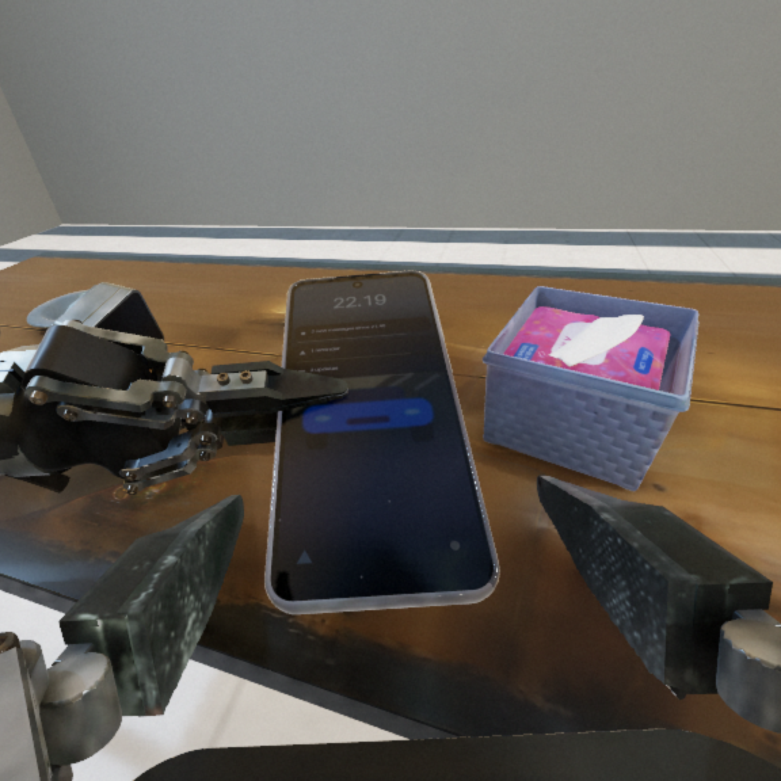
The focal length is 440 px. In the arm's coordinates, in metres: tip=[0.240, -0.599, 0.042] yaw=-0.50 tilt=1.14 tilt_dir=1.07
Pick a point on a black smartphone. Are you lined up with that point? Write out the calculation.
Black smartphone: pixel (377, 464)
Going straight down, the gripper lands at: (389, 544)
Offset right in the picture ≈ -0.002 m
Offset up in the picture ≈ 0.031 m
Picture right, in the arm's axes = (cos(yaw), sin(yaw)) = (cos(-0.50), sin(-0.50)) = (0.878, -0.479)
Picture up, in the arm's axes = (-sin(yaw), cos(yaw)) = (0.479, 0.878)
Move = offset right × picture right + offset up × picture up = -0.002 × (0.878, -0.479) + 0.031 × (0.479, 0.878) = (0.013, 0.028) m
Target = tip + move = (0.240, -0.599) + (0.013, 0.028) = (0.253, -0.571) m
Distance to move = √(0.013² + 0.028²) = 0.031 m
Lined up (within 0.02 m)? 0.031 ≥ 0.02, so no
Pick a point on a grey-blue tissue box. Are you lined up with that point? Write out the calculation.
Grey-blue tissue box: pixel (627, 445)
Going straight down, the gripper lands at: (389, 544)
Offset right in the picture ≈ 0.166 m
Offset up in the picture ≈ 0.122 m
Picture right, in the arm's axes = (cos(yaw), sin(yaw)) = (cos(-0.50), sin(-0.50)) = (0.878, -0.479)
Picture up, in the arm's axes = (-sin(yaw), cos(yaw)) = (0.479, 0.878)
Move = offset right × picture right + offset up × picture up = 0.166 × (0.878, -0.479) + 0.122 × (0.479, 0.878) = (0.204, 0.028) m
Target = tip + move = (0.240, -0.599) + (0.204, 0.028) = (0.444, -0.571) m
Distance to move = √(0.204² + 0.028²) = 0.206 m
Lined up (within 0.02 m)? 0.206 ≥ 0.02, so no
